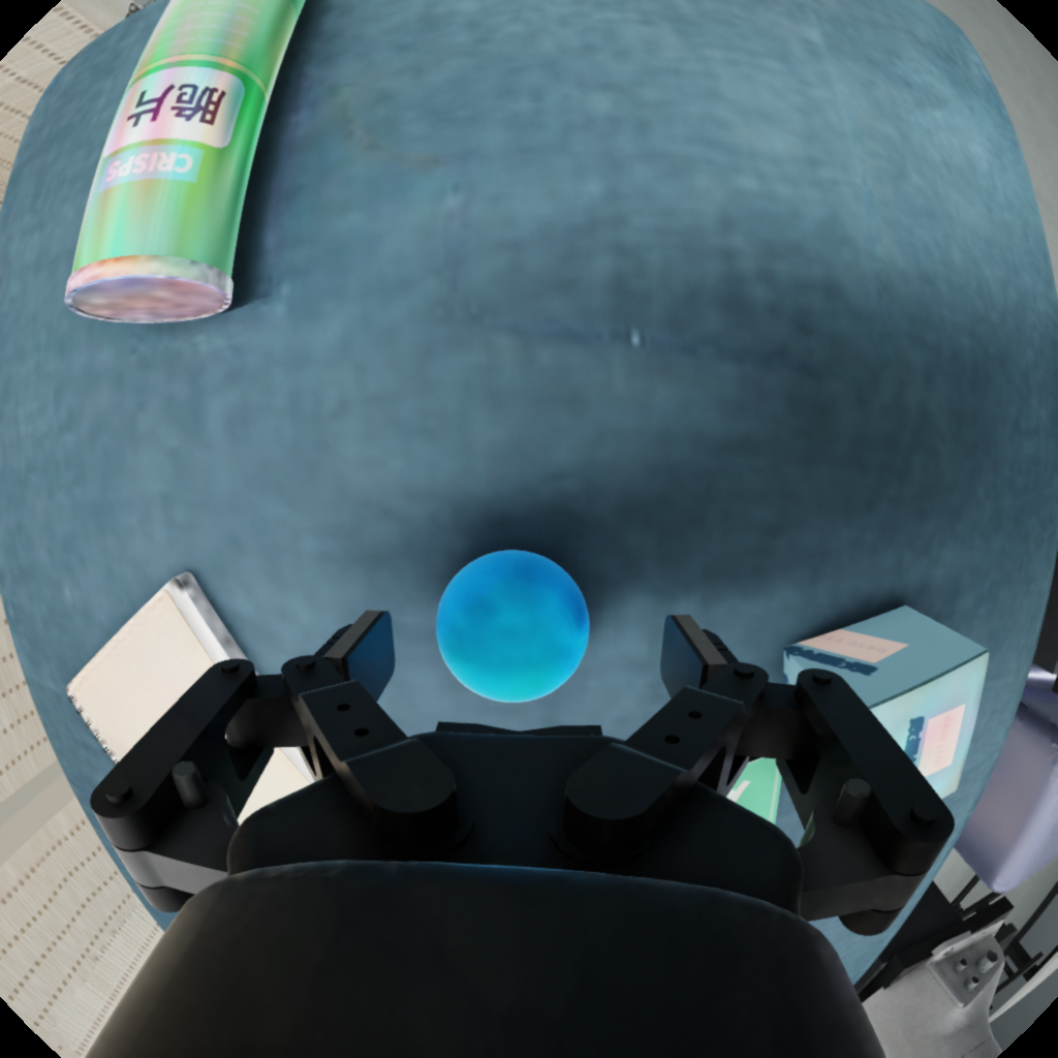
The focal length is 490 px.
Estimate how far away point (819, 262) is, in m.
0.155
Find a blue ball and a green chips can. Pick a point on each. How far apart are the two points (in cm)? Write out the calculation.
Blue ball: at (494, 636), depth ~ 13.4 cm
Green chips can: at (165, 151), depth ~ 9.4 cm
Gap across the image ~ 19.1 cm
Depth gap = 13.4 - 9.4 = 4.0 cm
Straight-line distance = sqrt(gap across the image**2 + depth gap**2) = sqrt(19.1**2 + 4.0**2) = 19.5 cm
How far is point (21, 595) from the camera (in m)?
0.192
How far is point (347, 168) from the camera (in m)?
0.151
